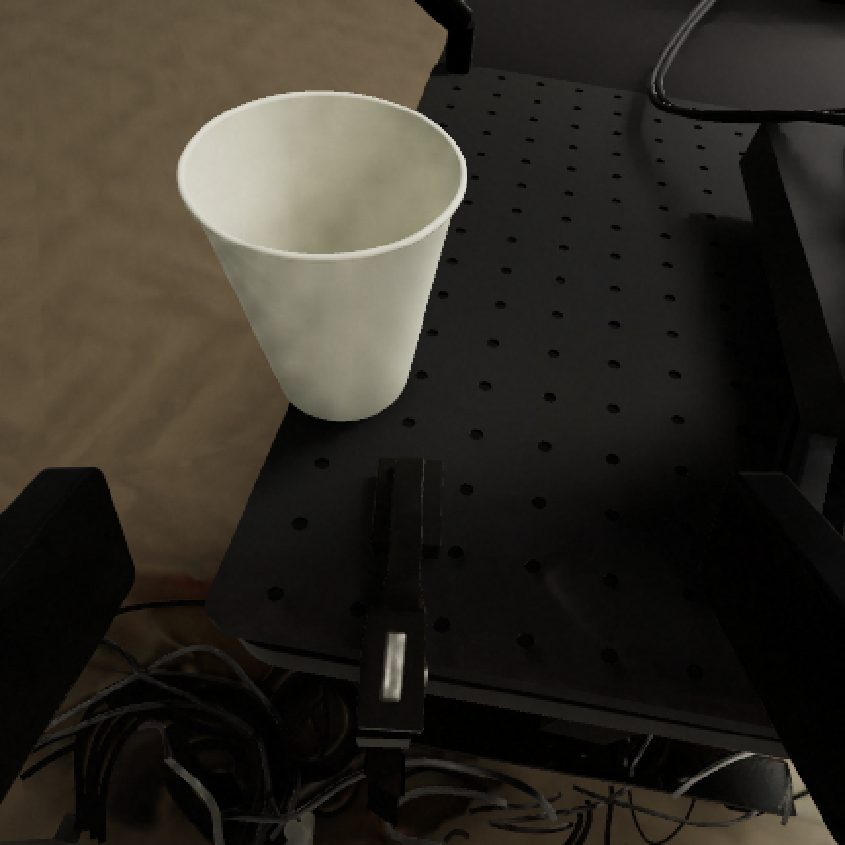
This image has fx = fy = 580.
Which direction along each gripper axis, and how far, to get the fingertips on the white paper cup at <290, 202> (centimetres)?
Answer: I'd say 5.5 centimetres to the left, 1.1 centimetres up and 17.0 centimetres forward.
does the gripper need to shift right to line up with pixel <513, 368>
Answer: Yes
whats the distance to pixel <417, 460> from the gripper fingers
Measure in centimetres.
Answer: 12.7 centimetres away.
Tool tip moves 40 centimetres along its heading. Still short of pixel <513, 368> afterwards?
Answer: No
